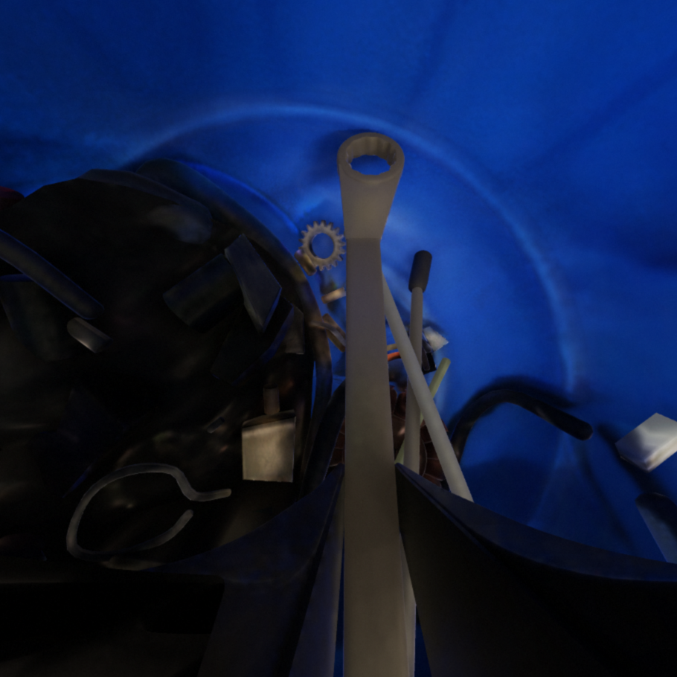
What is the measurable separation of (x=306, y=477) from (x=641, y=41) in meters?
0.222

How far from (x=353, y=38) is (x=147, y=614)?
0.193m

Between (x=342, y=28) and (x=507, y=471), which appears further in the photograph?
(x=507, y=471)

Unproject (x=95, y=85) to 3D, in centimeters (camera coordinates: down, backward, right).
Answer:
(-12.1, -11.8, -11.4)

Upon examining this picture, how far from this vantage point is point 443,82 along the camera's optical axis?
0.117 meters

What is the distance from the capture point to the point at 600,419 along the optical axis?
0.509 feet

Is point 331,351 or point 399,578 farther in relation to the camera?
point 331,351

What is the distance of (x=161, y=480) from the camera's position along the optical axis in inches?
5.32

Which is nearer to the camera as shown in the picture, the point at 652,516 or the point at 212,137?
the point at 652,516

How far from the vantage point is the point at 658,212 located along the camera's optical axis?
10.1 centimetres

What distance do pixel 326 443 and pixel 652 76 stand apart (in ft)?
0.661

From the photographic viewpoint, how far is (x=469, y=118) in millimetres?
126

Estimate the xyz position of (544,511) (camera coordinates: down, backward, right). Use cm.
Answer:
(12.5, -17.6, 15.2)

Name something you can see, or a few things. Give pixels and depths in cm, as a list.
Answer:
- metal gear (314, 231): 21.6 cm
- ring spanner (366, 610): 8.2 cm
- long extension bar (421, 384): 15.1 cm

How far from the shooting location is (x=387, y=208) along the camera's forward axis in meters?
0.141

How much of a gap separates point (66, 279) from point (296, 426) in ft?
0.478

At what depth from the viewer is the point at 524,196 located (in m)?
0.143

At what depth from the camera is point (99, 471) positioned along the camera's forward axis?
122 millimetres
